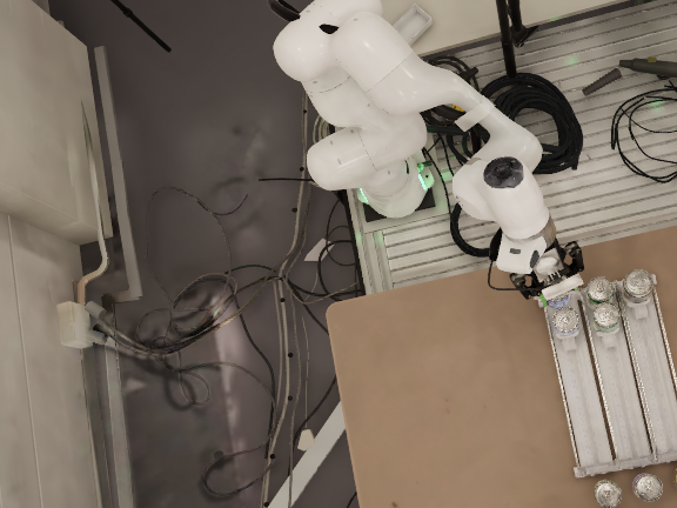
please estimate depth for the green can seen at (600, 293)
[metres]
I'd say 1.96 metres.
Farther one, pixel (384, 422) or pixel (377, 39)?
Pixel (384, 422), I'd say.
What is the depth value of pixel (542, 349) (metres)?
The camera is 2.10 metres from pixel (542, 349).
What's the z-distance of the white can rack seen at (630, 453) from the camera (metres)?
The depth is 2.00 metres.
